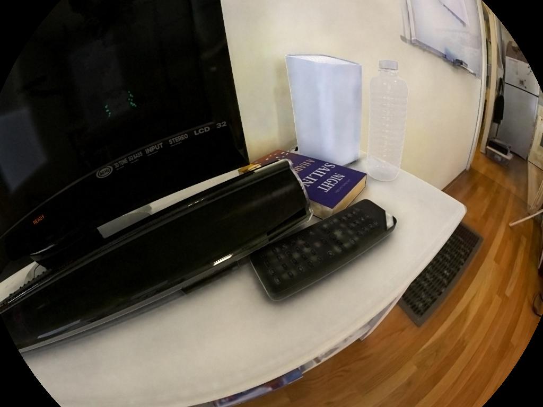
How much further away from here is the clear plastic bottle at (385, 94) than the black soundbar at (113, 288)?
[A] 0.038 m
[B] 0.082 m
B
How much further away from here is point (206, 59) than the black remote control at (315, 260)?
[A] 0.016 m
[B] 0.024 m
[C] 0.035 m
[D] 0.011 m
C
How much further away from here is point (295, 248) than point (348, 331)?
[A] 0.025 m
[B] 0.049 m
B
